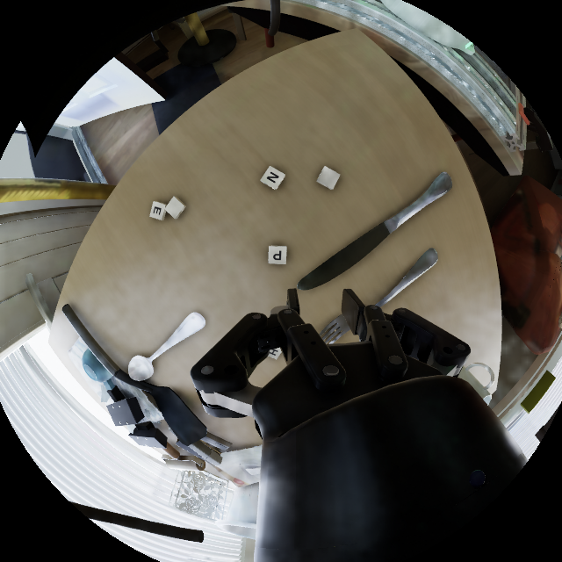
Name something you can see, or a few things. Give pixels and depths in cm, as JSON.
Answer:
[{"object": "gold pole", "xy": [68, 191], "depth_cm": 36.0}, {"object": "black spatula", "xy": [183, 428], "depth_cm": 27.6}, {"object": "fork", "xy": [428, 262], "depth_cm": 22.3}, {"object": "table knife", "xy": [377, 236], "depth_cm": 21.3}, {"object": "spoon", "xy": [197, 321], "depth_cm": 24.7}, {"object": "grey stapler", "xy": [212, 457], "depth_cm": 28.3}]

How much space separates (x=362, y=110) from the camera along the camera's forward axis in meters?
0.173

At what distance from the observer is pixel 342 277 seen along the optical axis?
0.232 m

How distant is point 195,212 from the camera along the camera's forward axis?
0.211 m

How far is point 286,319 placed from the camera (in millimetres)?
116

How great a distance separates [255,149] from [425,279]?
260 millimetres

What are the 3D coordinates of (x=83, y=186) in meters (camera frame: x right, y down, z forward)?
(-0.643, -0.308, 0.421)

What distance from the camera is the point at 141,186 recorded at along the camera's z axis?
0.199 m

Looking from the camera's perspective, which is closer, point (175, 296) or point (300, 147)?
point (300, 147)

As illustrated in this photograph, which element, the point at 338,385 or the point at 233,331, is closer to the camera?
the point at 338,385

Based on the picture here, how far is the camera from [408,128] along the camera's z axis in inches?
6.92

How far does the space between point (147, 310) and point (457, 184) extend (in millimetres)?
459

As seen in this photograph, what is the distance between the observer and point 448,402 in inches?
1.10

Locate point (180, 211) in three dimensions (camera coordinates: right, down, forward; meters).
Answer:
(-0.110, -0.076, 0.204)

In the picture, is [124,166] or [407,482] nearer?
[407,482]

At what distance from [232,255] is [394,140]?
23.5cm

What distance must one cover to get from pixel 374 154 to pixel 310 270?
153mm

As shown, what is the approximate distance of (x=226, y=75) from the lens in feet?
2.264
